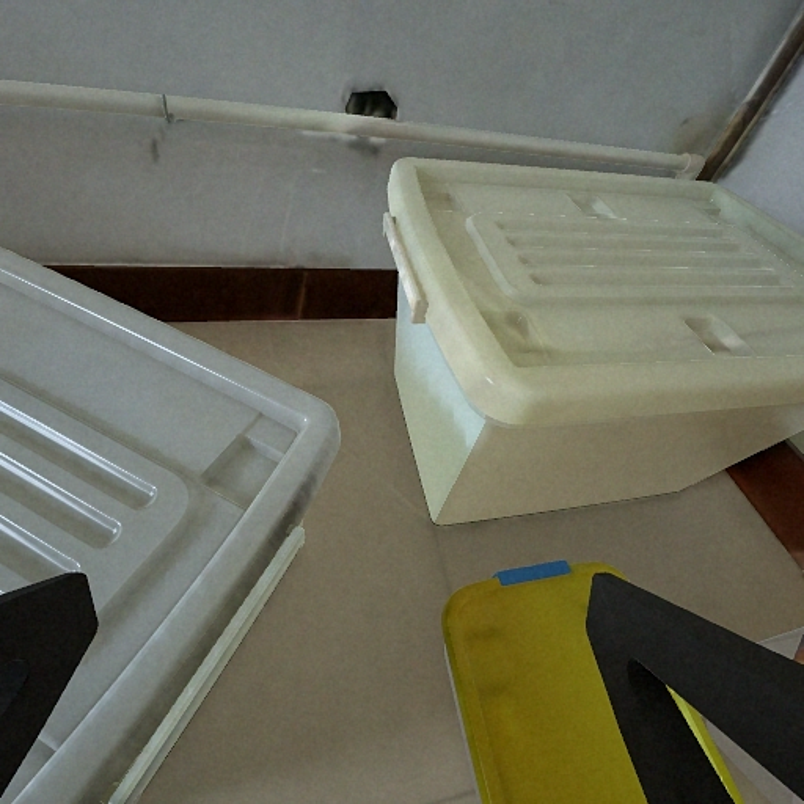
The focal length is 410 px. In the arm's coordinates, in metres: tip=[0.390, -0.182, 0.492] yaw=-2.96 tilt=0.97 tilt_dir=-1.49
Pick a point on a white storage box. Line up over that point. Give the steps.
White storage box: at (134, 773)
Where the gripper would land: (325, 713)
Error right in the picture ~ -0.093 m
Error up in the picture ~ -0.036 m
Picture right, in the arm's axes = (cos(yaw), sin(yaw)) = (cos(-2.96), sin(-2.96)) = (-0.984, -0.181)
Picture up, in the arm's axes = (-sin(yaw), cos(yaw)) = (0.181, -0.984)
Move = error right * picture right + error up * picture up = -0.093 * (-0.984, -0.181) + (-0.036) * (0.181, -0.984) = (0.085, 0.052) m
Target = tip + move = (0.390, -0.182) + (0.085, 0.052) = (0.475, -0.130) m
Distance to move = sqrt(0.085**2 + 0.052**2) = 0.100 m
Lined up already (within 0.02 m)? 0.100 >= 0.02, so no
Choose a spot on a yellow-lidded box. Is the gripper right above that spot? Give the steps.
Yellow-lidded box: at (542, 572)
Where the gripper would land: (325, 713)
Error right in the picture ~ 0.216 m
Error up in the picture ~ 0.117 m
Picture right, in the arm's axes = (cos(yaw), sin(yaw)) = (cos(-2.96), sin(-2.96)) = (-0.984, -0.181)
Picture up, in the arm's axes = (-sin(yaw), cos(yaw)) = (0.181, -0.984)
Move = error right * picture right + error up * picture up = 0.216 * (-0.984, -0.181) + 0.117 * (0.181, -0.984) = (-0.191, -0.154) m
Target = tip + move = (0.390, -0.182) + (-0.191, -0.154) = (0.199, -0.336) m
Distance to move = sqrt((-0.191)**2 + (-0.154)**2) = 0.245 m
Lined up (within 0.02 m)? 0.245 >= 0.02, so no
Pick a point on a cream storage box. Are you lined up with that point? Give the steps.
Cream storage box: at (486, 454)
Where the gripper would land: (325, 713)
Error right in the picture ~ 0.139 m
Error up in the picture ~ 0.207 m
Picture right, in the arm's axes = (cos(yaw), sin(yaw)) = (cos(-2.96), sin(-2.96)) = (-0.984, -0.181)
Picture up, in the arm's axes = (-sin(yaw), cos(yaw)) = (0.181, -0.984)
Move = error right * picture right + error up * picture up = 0.139 * (-0.984, -0.181) + 0.207 * (0.181, -0.984) = (-0.099, -0.229) m
Target = tip + move = (0.390, -0.182) + (-0.099, -0.229) = (0.291, -0.411) m
Distance to move = sqrt((-0.099)**2 + (-0.229)**2) = 0.249 m
Lined up (within 0.02 m)? 0.249 >= 0.02, so no
